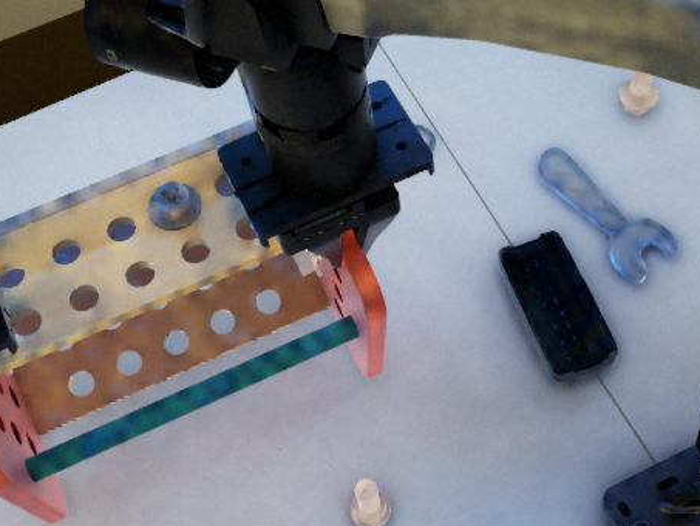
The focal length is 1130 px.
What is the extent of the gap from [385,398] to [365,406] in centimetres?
1.6

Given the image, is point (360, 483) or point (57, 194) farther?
point (57, 194)

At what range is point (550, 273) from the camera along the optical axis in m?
0.851

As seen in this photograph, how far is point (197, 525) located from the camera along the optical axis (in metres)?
0.783

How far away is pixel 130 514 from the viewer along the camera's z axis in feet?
2.594

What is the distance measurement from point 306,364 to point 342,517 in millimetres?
118

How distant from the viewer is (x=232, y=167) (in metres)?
0.599

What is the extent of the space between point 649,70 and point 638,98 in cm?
50.6

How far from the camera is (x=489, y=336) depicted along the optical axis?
0.833 meters

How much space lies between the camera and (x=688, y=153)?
2.939 feet

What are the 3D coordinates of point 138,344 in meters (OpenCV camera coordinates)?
(-0.147, 0.056, 0.790)

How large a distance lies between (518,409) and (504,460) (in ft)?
0.130

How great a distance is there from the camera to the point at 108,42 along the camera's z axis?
53.6 cm

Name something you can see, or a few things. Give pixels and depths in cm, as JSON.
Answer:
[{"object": "toy wrench", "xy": [589, 204], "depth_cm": 87.2}, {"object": "toy hex bolt", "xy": [637, 99], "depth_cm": 90.4}, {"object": "black plastic case", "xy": [544, 283], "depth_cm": 84.7}]

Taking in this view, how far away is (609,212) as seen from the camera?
867mm

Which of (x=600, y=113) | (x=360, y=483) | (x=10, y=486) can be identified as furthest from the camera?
(x=600, y=113)

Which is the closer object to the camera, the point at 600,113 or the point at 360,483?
the point at 360,483

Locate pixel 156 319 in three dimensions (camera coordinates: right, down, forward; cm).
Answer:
(-13.5, 3.9, 79.5)
